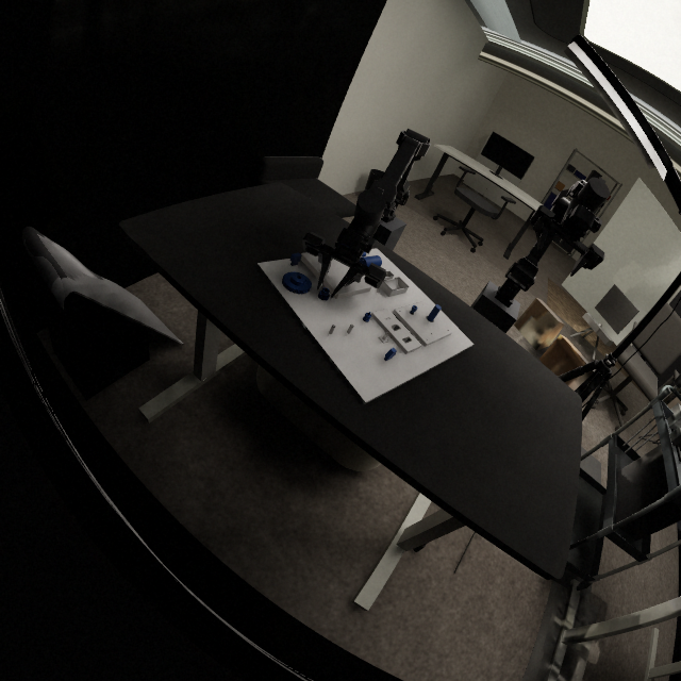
The distance between the lens and the large blue gear at pixel (289, 280) is 720 mm.
The distance between the camera and the cart at pixel (591, 509) comes out to 1465 mm.
The distance between the lens and pixel (236, 329) is 601 mm.
